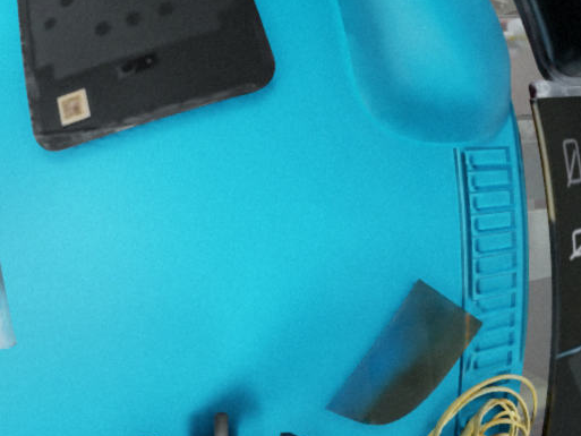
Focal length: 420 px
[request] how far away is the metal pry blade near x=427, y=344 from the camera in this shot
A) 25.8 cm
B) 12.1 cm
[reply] B)
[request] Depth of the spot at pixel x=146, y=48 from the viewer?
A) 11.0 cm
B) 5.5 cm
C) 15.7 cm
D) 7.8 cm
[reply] A)
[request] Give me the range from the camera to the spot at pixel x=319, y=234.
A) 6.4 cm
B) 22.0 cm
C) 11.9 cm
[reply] C)
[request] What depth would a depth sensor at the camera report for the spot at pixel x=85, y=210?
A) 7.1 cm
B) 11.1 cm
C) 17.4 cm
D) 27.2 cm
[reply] B)
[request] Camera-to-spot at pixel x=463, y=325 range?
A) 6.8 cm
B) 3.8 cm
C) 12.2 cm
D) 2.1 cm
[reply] C)
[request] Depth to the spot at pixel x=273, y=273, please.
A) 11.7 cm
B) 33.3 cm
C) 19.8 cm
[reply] A)
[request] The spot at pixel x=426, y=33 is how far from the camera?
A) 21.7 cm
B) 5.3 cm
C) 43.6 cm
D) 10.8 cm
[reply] D)
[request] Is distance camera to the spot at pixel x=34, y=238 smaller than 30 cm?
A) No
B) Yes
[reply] B)
